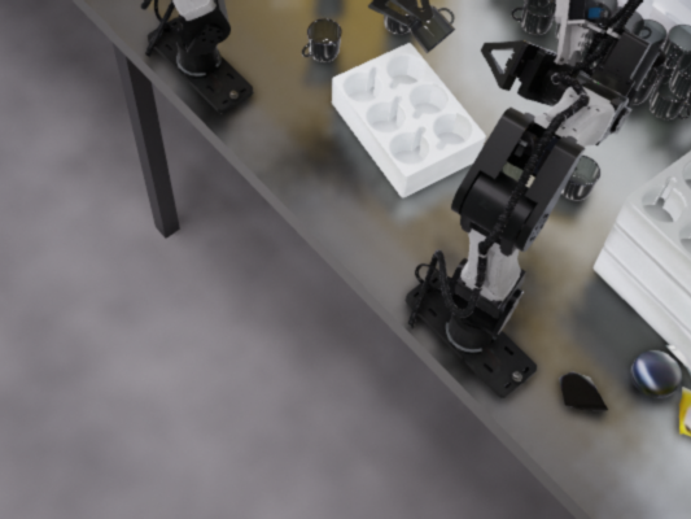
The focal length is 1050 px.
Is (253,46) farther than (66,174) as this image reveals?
No

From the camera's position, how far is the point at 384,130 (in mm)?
1632

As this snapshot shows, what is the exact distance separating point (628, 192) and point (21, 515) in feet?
4.30

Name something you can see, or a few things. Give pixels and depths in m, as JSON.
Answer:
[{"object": "grey drinking glass", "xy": [686, 69], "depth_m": 1.637}]

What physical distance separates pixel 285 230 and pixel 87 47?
29.03 inches

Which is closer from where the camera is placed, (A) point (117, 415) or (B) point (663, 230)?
(B) point (663, 230)

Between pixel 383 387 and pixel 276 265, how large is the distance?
0.37 meters

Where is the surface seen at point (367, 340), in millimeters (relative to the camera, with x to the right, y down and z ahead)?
(48, 175, 2280)

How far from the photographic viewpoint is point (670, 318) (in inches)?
56.74

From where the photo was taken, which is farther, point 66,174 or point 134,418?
point 66,174

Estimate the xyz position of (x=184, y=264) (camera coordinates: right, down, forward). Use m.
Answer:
(-0.360, 0.010, 2.355)

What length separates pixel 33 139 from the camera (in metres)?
2.50

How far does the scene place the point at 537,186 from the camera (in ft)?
3.60

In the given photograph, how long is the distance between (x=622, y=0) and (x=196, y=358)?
1122 mm

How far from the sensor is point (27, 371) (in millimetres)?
2215

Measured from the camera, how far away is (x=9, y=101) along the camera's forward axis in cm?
255.7

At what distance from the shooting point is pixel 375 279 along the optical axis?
1.51 metres

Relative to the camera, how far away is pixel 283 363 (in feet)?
7.37
